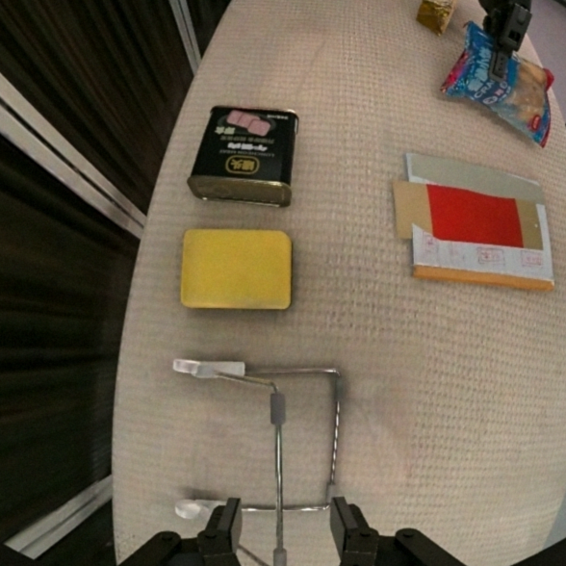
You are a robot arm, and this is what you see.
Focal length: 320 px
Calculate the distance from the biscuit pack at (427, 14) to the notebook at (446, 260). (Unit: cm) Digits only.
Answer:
41
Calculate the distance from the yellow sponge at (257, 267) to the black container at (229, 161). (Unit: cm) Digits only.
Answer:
10
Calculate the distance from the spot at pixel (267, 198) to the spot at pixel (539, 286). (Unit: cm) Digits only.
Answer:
33
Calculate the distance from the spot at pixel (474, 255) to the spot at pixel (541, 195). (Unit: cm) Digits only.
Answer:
16
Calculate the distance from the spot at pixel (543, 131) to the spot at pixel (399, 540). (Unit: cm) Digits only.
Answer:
49
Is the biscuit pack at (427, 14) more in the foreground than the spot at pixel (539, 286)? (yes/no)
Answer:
no
